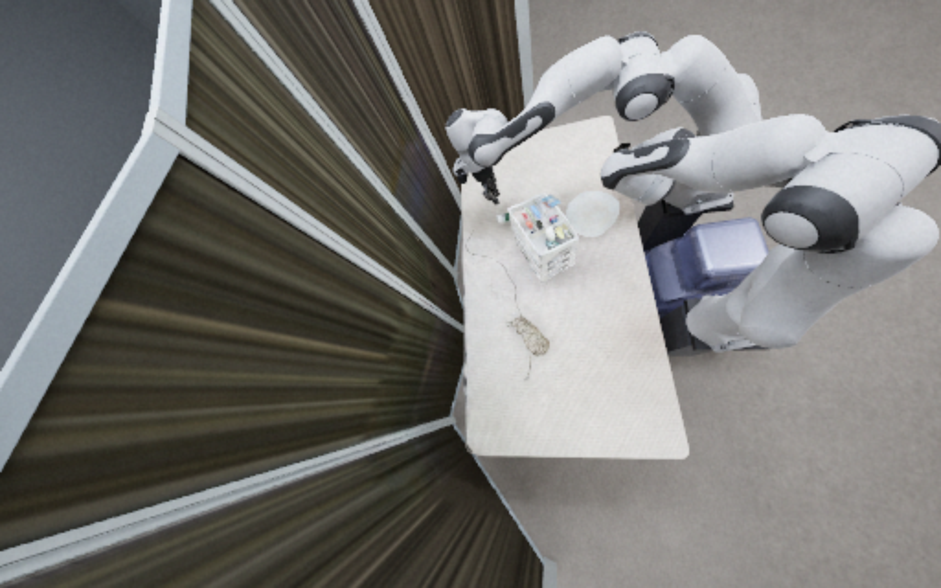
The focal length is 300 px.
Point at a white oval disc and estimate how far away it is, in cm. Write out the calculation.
Pixel: (583, 219)
Edges: (576, 196), (608, 228)
Apparent size = sqrt((608 - 576)**2 + (228 - 196)**2) = 45 px
Real size ~ 18.6 cm
Depth = focal length * real size / apparent size = 300 * 18.6 / 45 = 124.0 cm
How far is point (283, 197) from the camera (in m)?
0.572
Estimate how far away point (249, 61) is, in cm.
64.3
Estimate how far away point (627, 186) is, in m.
0.776
